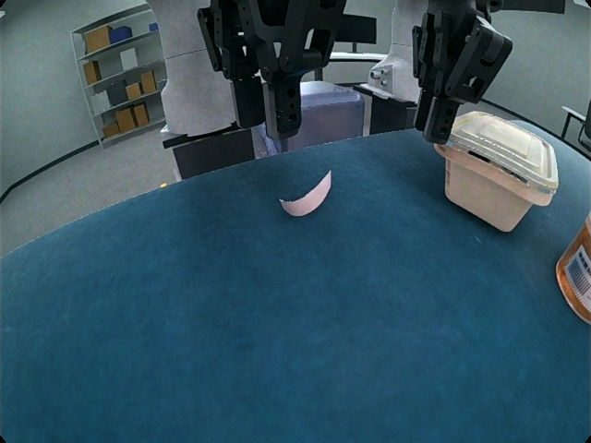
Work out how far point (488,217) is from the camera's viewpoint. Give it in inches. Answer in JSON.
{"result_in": 7.5}
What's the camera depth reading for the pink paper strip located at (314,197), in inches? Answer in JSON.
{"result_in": 8.6}
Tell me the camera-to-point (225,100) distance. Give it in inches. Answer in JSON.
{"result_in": 15.0}
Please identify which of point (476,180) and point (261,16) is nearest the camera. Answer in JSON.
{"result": "point (261,16)"}
